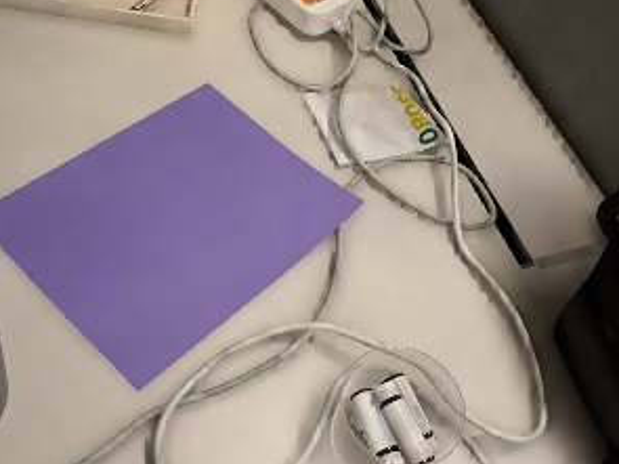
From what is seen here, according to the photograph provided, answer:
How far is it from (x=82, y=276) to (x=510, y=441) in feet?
1.458

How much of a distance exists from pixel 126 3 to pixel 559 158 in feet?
1.951

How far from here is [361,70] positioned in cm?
105.6

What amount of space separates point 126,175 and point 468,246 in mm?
391

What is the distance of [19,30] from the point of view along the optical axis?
0.990 m

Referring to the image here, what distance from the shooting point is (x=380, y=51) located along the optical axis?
108.6cm

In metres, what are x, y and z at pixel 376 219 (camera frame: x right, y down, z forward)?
(0.077, -0.014, 0.910)

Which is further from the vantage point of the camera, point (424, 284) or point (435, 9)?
point (435, 9)

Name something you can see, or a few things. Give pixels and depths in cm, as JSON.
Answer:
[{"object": "small bottle", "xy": [389, 397], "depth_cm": 70.8}, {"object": "purple mat", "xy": [183, 221], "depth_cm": 86.0}]

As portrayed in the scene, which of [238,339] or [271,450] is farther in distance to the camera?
[238,339]

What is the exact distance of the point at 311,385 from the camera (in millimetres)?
774

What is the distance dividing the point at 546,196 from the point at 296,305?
36.1cm

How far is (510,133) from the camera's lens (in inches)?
40.68

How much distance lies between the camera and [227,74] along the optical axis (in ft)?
3.306

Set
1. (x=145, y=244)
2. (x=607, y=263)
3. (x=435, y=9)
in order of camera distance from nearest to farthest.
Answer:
(x=607, y=263) < (x=145, y=244) < (x=435, y=9)

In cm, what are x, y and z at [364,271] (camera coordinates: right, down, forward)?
(5.9, 4.3, 86.4)

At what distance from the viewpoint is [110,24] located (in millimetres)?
1025

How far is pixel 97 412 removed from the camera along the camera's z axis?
0.723 metres
